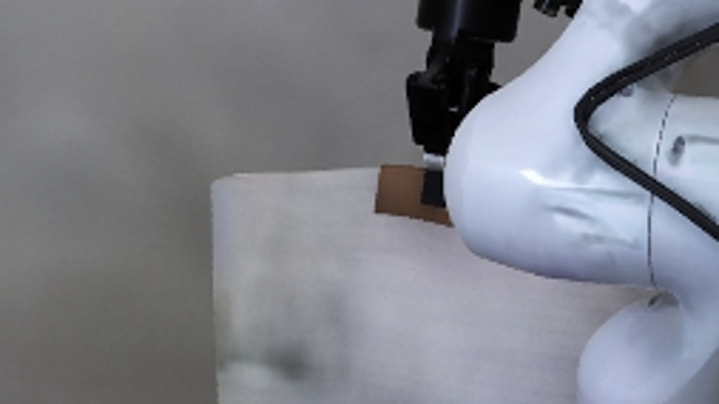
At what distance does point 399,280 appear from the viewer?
8.735ft

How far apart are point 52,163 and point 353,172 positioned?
1.885 ft

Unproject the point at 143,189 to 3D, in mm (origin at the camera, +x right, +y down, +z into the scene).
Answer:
(-192, -11, 3202)

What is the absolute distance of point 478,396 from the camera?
2640mm

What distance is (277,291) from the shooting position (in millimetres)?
2718

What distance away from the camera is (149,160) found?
3.185m

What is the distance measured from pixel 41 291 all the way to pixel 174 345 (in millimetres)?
135

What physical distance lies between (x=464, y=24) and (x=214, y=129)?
602mm

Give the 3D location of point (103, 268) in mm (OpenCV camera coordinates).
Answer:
(-230, 60, 3247)

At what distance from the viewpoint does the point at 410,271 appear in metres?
2.661

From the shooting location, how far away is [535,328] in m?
2.644

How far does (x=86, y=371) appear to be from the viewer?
130.27 inches

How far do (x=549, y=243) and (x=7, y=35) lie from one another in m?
1.184

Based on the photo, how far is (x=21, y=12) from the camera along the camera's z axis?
10.158 ft

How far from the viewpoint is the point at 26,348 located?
3.292 metres

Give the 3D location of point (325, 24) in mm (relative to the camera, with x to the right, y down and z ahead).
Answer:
(-29, -153, 3117)

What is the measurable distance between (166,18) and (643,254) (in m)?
1.170
